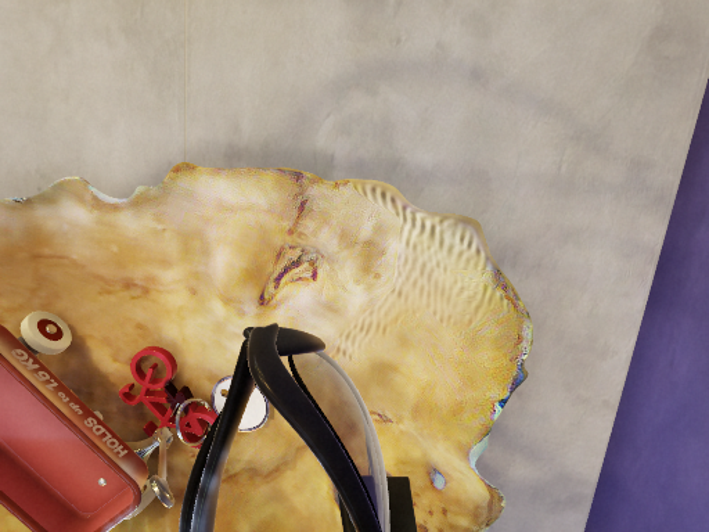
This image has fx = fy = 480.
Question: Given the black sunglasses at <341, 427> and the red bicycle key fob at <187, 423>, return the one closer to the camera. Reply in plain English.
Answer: In the comparison between the black sunglasses at <341, 427> and the red bicycle key fob at <187, 423>, the closer to the camera is the black sunglasses.

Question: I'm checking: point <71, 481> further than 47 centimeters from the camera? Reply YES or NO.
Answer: NO

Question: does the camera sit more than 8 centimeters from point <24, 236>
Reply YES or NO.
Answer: YES

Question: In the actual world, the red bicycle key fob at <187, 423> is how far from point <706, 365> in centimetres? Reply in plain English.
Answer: Straight-line distance, the red bicycle key fob at <187, 423> to point <706, 365>: 24.7 centimeters.

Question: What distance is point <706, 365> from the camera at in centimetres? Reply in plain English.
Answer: The photo places point <706, 365> at a depth of 22.3 centimeters.

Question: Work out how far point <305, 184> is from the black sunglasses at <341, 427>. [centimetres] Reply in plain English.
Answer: Measured in 3D, the distance from point <305, 184> to the black sunglasses at <341, 427> is 9.5 centimeters.

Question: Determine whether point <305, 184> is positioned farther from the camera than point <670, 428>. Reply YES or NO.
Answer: NO

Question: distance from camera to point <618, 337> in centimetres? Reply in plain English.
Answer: The distance between the camera and point <618, 337> comes out to 23.6 centimeters.

